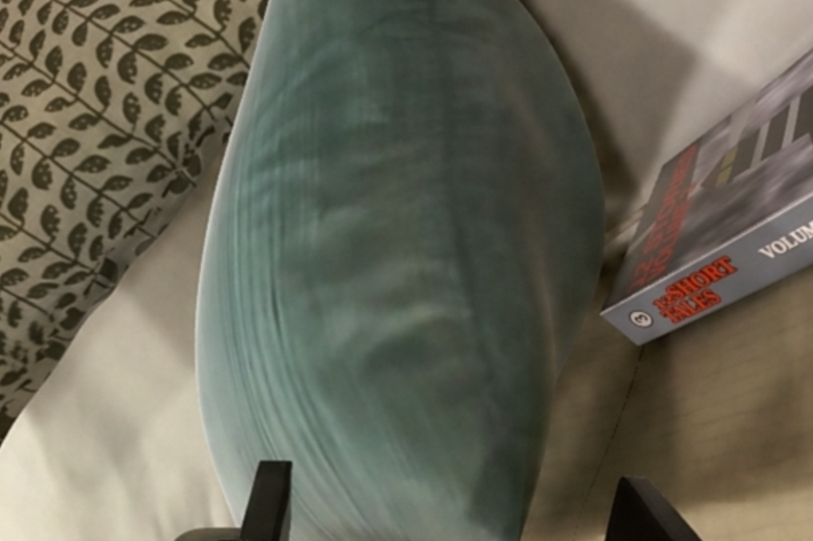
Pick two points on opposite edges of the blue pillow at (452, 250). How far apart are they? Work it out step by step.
Physical size: about 16.4 cm
Endpoints: (217, 184), (594, 291)
Size in the image = sqrt((594 - 217)^2 + (291 - 184)^2) = 392 px
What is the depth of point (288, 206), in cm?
25.6
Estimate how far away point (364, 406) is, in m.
0.20
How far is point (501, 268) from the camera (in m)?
0.20
